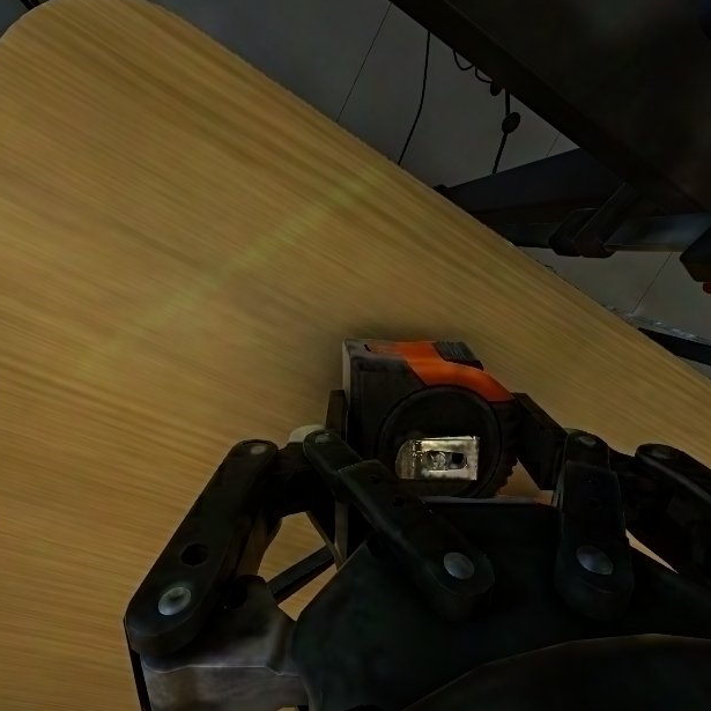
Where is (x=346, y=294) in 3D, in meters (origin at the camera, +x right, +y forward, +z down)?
(-0.004, 0.172, -0.027)

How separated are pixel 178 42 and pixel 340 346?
127mm

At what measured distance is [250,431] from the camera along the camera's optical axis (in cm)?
18.3

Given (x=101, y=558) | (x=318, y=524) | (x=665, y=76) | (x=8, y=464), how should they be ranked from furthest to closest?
(x=101, y=558), (x=8, y=464), (x=665, y=76), (x=318, y=524)

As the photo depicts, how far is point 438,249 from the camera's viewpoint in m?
0.173

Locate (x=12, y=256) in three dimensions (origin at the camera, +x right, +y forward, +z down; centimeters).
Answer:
(-13.0, 14.7, -3.8)

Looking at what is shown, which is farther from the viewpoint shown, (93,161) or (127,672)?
(127,672)

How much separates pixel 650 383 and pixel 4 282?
12.06 inches

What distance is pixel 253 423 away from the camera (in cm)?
18.3

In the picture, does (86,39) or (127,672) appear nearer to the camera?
(86,39)

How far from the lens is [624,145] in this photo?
145 millimetres

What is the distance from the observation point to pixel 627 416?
217 mm

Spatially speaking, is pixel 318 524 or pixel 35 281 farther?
pixel 35 281

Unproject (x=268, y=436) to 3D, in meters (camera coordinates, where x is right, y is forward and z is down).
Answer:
(-0.041, 0.186, 0.038)

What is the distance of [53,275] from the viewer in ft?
0.497

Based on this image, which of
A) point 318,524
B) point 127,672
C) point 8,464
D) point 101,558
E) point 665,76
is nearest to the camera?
point 318,524

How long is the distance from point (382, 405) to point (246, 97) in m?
0.124

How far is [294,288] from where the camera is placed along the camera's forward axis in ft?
0.550

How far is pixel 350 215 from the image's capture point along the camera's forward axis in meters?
0.163

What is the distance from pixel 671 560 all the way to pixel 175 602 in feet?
0.405

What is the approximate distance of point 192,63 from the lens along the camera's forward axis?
0.139 metres

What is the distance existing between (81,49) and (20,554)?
0.213 m

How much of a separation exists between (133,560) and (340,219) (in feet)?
0.626
